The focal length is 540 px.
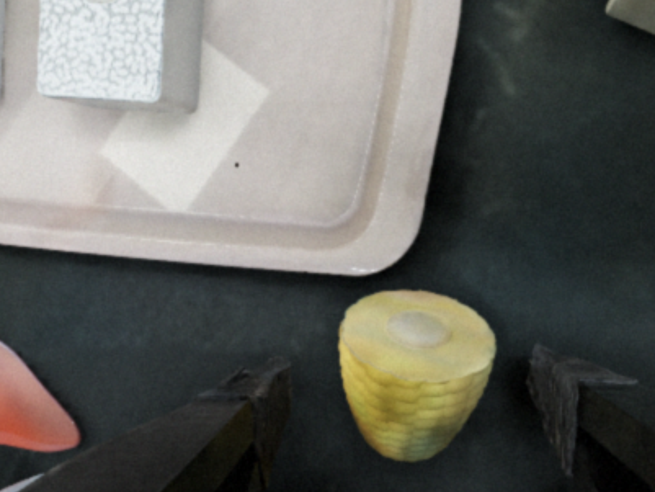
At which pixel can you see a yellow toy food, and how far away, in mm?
[407, 353], 126 mm

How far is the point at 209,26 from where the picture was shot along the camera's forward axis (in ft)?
0.540

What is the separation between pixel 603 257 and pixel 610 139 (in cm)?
3.2

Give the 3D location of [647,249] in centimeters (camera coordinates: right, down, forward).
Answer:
(8.8, 0.1, 13.8)

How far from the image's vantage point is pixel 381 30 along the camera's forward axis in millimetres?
150

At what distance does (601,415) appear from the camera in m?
0.100

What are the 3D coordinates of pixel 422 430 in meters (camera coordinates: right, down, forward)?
(0.023, 0.042, 0.126)

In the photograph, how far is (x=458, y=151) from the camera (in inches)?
5.89

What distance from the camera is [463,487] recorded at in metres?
0.158

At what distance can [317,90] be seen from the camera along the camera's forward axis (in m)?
0.157

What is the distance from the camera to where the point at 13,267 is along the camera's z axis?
0.194 m

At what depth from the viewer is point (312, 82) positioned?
0.157m

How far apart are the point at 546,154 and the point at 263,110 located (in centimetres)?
8.2

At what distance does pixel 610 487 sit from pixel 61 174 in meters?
0.174

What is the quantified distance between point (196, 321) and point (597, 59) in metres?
0.140
